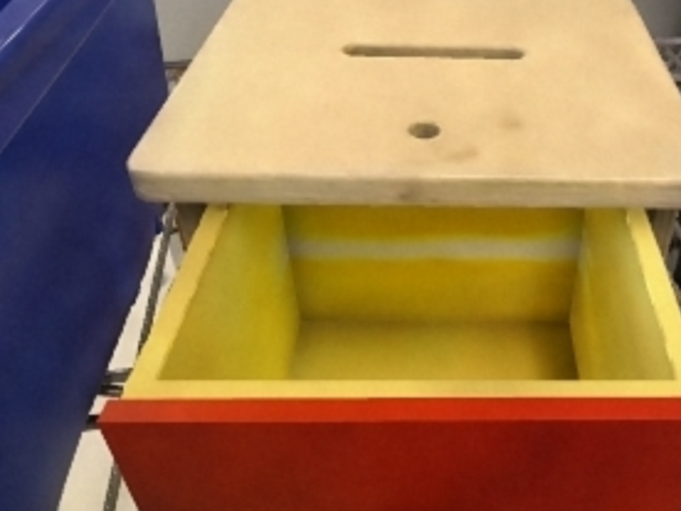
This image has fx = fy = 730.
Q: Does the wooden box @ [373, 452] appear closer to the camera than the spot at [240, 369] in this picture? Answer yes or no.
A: Yes.
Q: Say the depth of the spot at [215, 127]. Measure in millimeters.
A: ~207 mm.
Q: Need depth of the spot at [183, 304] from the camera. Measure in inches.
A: ~6.6 in.
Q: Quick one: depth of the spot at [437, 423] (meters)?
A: ~0.134 m.
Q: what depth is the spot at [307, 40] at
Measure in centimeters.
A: ~24.9 cm.
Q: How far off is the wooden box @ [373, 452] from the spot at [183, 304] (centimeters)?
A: ~5.5 cm.
